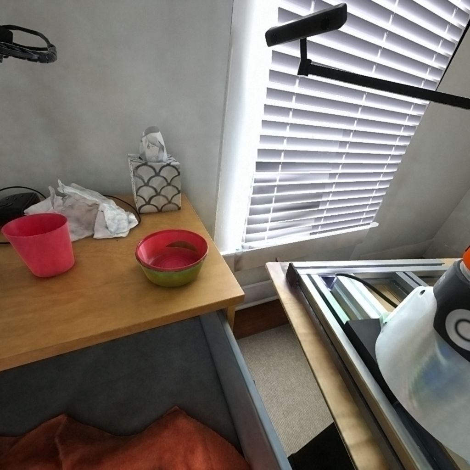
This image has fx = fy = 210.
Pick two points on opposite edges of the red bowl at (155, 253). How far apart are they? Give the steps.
True size ≈ 12.2 cm
Edges: (135, 250), (207, 250)
Apparent size = 207 - 135 = 72 px
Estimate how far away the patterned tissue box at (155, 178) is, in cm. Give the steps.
True size ≈ 20.8 cm
Edges: (148, 127), (161, 212)
Apparent size = √((161 - 148)² + (212 - 127)²) = 86 px
Distance = focal length × true size / apparent size = 210 × 20.8 / 86 = 50.8 cm
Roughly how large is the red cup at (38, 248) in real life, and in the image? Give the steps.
True size ≈ 10.4 cm
Edges: (32, 214), (43, 277)
Apparent size = √((43 - 32)² + (277 - 214)²) = 64 px
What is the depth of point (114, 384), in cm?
41.3
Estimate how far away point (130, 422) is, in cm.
36.8
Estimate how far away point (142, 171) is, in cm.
50.5
